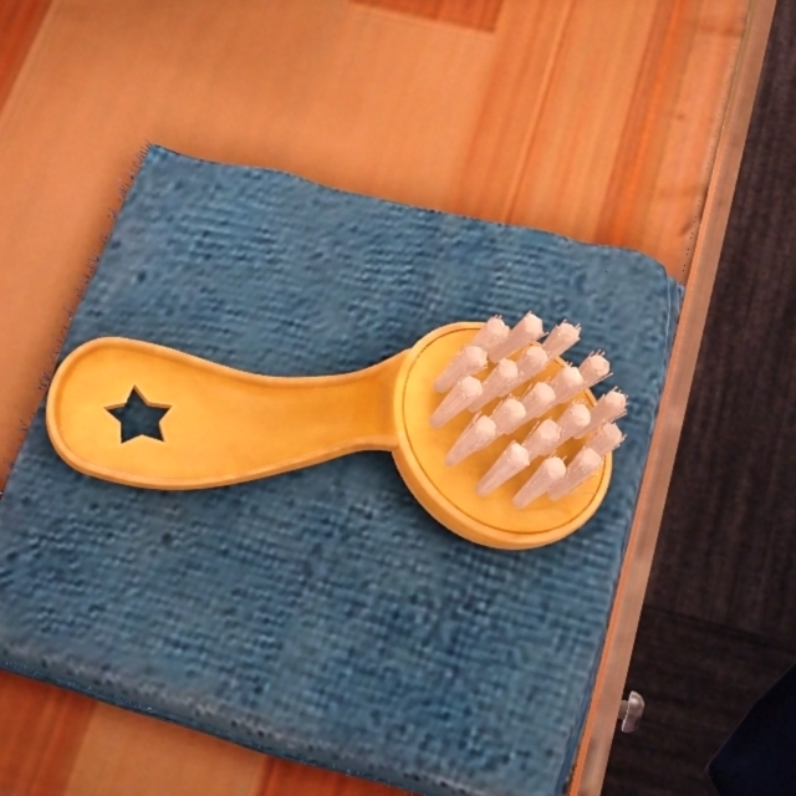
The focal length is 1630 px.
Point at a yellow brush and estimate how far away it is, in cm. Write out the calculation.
Position in the image: (483, 475)
Opposite edges: (71, 354), (616, 447)
Apparent size = sqrt((616 - 71)^2 + (447 - 354)^2) = 553 px
Actual size: about 9.6 cm
Depth = focal length * actual size / apparent size = 1630 * 9.6 / 553 = 28.3 cm
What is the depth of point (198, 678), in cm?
27.0
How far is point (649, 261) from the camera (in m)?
0.299
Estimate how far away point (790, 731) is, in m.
0.269
